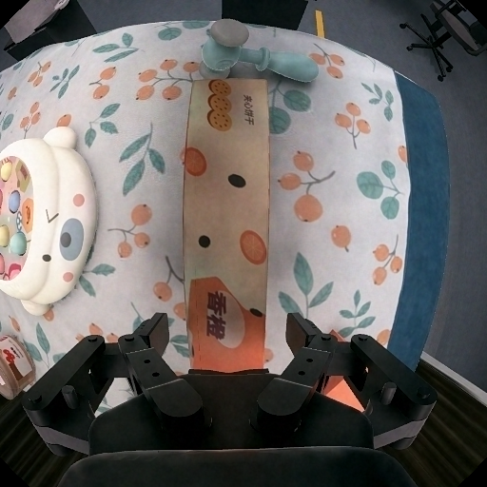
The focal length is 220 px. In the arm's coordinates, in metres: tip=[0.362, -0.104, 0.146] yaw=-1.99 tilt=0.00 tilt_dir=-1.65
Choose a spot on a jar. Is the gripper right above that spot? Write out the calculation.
Jar: at (25, 367)
Where the gripper would land: (226, 296)
Error right in the picture ≈ -0.297 m
Error up in the picture ≈ -0.127 m
Picture right, in the arm's axes = (cos(yaw), sin(yaw)) = (cos(-1.99), sin(-1.99)) = (-0.407, -0.913)
Picture up, in the arm's axes = (-sin(yaw), cos(yaw)) = (0.913, -0.407)
Move = error right × picture right + error up × picture up = -0.297 × (-0.407, -0.913) + (-0.127) × (0.913, -0.407) = (0.005, 0.323) m
Goal = tip + move = (0.362, -0.104) + (0.005, 0.323) = (0.367, 0.219) m
Length of the move = √(0.005² + 0.323²) = 0.323 m
Lined up (within 0.02 m)? 0.323 ≥ 0.02, so no
